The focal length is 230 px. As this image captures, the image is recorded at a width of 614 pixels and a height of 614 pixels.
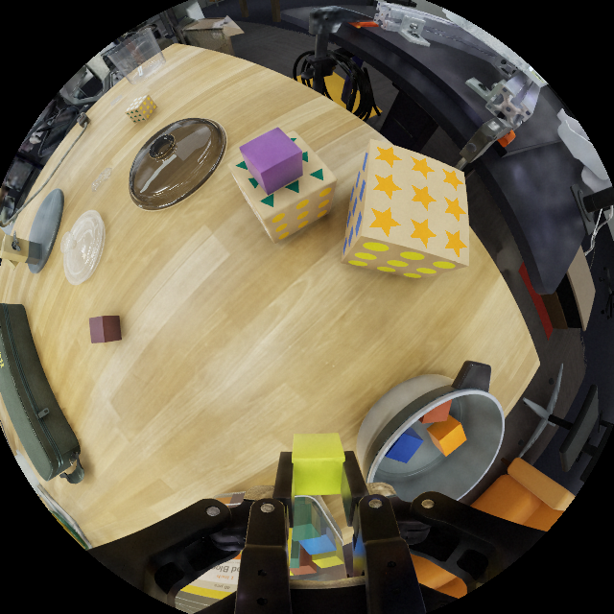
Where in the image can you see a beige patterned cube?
[314,203]

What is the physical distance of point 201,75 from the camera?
0.18m

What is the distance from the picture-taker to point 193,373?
6.95 inches

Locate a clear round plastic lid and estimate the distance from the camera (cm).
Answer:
(78,264), 16.0 cm

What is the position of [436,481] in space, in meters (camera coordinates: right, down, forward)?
(0.127, 0.171, 0.150)

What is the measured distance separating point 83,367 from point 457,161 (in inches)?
65.61

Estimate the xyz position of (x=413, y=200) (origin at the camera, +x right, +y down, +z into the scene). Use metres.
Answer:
(0.060, -0.060, 0.109)

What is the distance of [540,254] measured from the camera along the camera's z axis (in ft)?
0.46

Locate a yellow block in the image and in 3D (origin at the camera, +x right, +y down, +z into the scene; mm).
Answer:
(315, 449), at (4, 71, 97)

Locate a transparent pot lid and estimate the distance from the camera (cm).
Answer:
(169, 178), 15.9 cm

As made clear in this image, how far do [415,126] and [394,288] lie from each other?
30.3cm

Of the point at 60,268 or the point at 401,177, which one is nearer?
the point at 401,177

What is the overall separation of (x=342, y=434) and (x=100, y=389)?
0.904 ft

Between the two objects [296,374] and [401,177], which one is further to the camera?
[296,374]

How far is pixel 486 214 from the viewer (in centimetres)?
92.8

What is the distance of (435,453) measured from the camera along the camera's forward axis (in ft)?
0.57

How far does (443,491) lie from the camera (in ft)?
0.44

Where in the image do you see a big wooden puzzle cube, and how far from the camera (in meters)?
(407,200), 0.109 meters

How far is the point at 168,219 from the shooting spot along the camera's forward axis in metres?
0.18

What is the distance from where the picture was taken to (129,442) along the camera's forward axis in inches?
6.88

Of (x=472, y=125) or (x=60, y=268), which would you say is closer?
(x=472, y=125)

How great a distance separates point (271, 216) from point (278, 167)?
0.102ft
